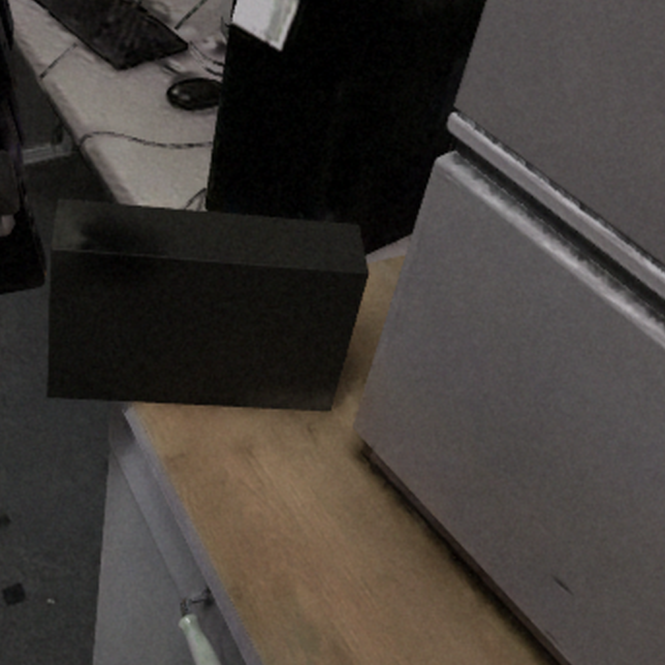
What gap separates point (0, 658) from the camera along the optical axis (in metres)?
1.634

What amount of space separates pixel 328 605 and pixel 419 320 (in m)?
0.222

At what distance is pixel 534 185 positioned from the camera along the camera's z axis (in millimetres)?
612

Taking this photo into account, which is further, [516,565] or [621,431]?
[516,565]

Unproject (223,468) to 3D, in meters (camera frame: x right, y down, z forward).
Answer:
(-0.088, 0.109, 0.851)

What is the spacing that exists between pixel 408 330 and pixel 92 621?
1150mm

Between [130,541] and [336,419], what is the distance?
0.284m

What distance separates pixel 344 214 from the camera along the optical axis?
133.4 centimetres

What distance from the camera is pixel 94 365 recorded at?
846 millimetres

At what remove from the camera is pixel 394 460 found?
2.677 ft

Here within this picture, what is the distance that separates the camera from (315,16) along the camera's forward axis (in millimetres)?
1146

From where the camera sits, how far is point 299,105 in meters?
1.223

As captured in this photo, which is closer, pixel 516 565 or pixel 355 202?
pixel 516 565

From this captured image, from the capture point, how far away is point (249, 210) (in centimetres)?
137.6

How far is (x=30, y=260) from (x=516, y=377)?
1.493 feet

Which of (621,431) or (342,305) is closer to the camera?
(621,431)

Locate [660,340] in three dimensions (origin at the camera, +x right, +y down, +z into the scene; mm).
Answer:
(182, 4, 579)
